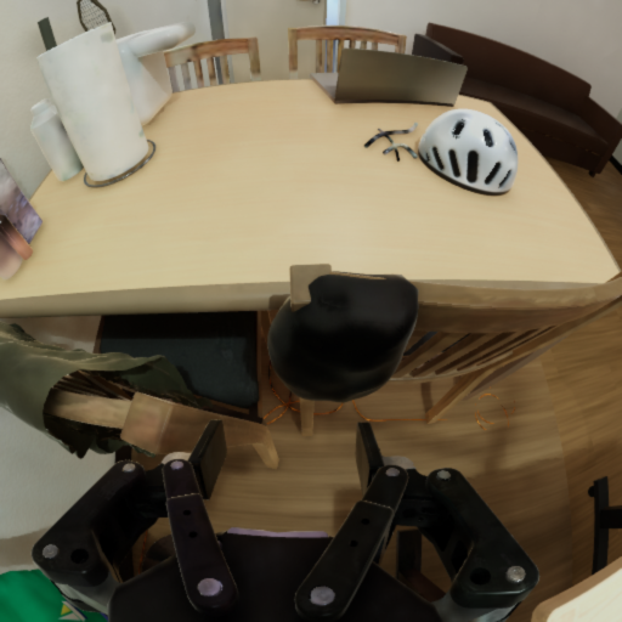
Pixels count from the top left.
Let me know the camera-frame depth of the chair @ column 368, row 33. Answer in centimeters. In this image, the depth of the chair @ column 368, row 33 is roughly 88.0 centimeters.
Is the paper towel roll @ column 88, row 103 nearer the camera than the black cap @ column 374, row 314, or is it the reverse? Checking the paper towel roll @ column 88, row 103 against the black cap @ column 374, row 314, the one with less depth is the black cap.
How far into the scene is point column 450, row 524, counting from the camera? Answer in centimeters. From the viewpoint of this photo, point column 450, row 524 is 9.2 centimeters away.
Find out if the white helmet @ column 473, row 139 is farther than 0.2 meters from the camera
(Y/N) Y
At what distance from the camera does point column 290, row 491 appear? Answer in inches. From the lens, point column 290, row 491 is about 35.1 inches away.
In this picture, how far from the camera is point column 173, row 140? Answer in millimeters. From the lens, point column 173, row 140 is about 536 millimeters away.
